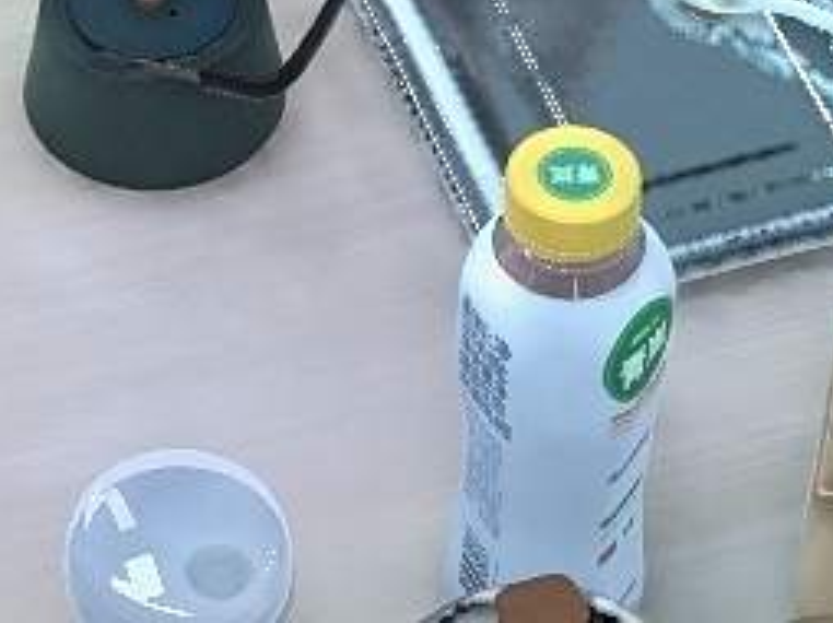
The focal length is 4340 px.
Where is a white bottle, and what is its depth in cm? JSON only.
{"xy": [529, 352], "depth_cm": 129.5}
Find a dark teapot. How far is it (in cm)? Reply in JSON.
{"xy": [136, 103], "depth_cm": 153.4}
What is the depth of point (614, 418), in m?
1.31
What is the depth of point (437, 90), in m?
1.57
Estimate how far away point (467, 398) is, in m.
1.34
